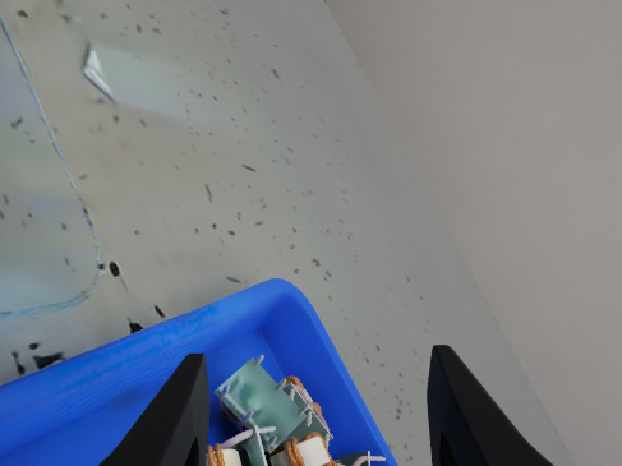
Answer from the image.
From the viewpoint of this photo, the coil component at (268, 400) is 0.353 m away.
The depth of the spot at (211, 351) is 0.384 m.
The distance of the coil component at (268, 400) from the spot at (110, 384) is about 0.083 m.
